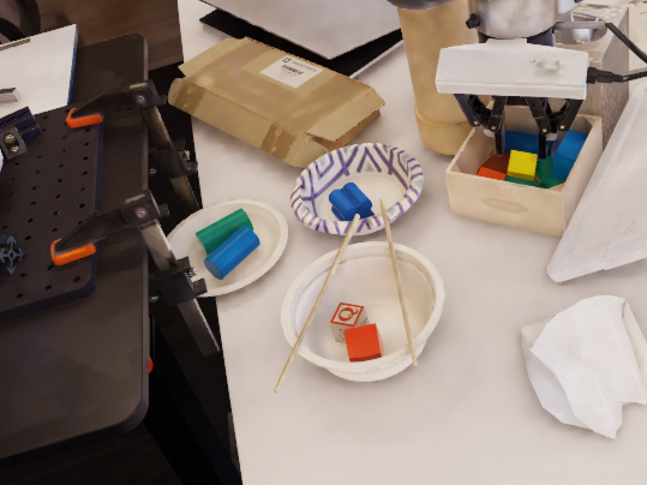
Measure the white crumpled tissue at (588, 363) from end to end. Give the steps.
True span ≈ 10.9 cm
Edge pixels: (563, 310), (619, 426)
Apparent span = √((619 - 563)² + (426 - 310)²) = 129 px
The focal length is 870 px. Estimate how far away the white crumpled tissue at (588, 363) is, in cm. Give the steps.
Distance from the camera = focal length × true span / apparent span = 870 × 10.9 / 129 = 73.5 cm
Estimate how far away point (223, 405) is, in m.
1.754
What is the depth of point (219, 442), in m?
1.236
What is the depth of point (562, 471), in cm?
71.0
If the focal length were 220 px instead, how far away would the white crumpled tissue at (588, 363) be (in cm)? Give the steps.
Distance from the camera = focal length × true span / apparent span = 220 × 10.9 / 129 = 18.6 cm
